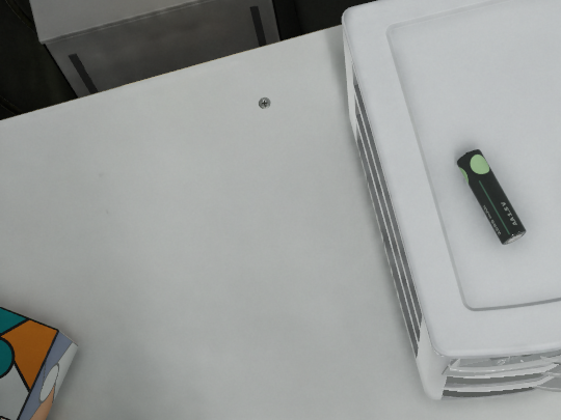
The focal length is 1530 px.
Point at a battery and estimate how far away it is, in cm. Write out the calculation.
Location: (488, 183)
Edge pixels: (466, 153), (515, 240)
Span in pixels = √((515 - 466)² + (240 - 153)²) = 100 px
True span ≈ 5.1 cm
Depth = focal length × true span / span in pixels = 1530 × 5.1 / 100 = 78.0 cm
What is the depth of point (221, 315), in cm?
94.3
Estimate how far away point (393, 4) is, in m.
0.817
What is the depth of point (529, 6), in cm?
82.0
